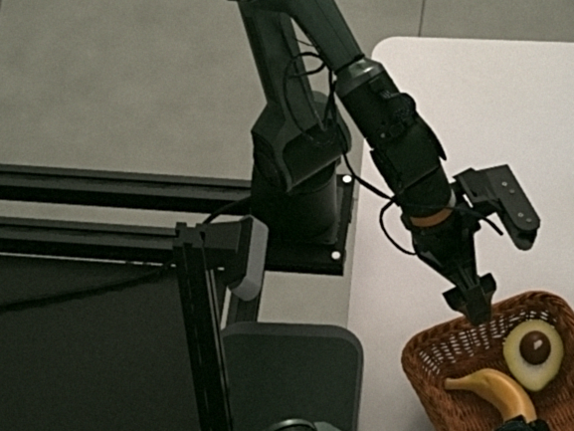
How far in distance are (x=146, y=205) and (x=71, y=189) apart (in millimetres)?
87

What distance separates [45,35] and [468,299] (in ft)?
5.237

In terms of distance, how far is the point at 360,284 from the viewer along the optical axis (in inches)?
175.48

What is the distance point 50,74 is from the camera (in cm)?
560.7

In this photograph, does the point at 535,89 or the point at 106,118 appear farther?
the point at 106,118

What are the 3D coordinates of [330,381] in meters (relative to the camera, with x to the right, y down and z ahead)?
(0.048, 0.180, 4.348)

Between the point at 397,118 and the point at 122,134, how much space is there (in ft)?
4.881

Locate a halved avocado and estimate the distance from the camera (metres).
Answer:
(535, 358), 4.313 metres

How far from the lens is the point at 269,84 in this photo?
427.4 centimetres

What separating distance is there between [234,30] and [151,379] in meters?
1.329

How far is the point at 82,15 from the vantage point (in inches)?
223.01

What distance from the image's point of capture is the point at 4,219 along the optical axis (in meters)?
4.487

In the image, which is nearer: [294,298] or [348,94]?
[348,94]

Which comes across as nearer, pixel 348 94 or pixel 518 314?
pixel 348 94

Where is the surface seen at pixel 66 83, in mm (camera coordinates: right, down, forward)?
(-308, -185, 5596)

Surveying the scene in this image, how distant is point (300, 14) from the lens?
4.104 meters

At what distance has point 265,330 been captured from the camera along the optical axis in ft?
14.413

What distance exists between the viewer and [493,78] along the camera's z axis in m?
4.611

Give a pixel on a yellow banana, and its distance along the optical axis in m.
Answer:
(504, 391), 4.297 m
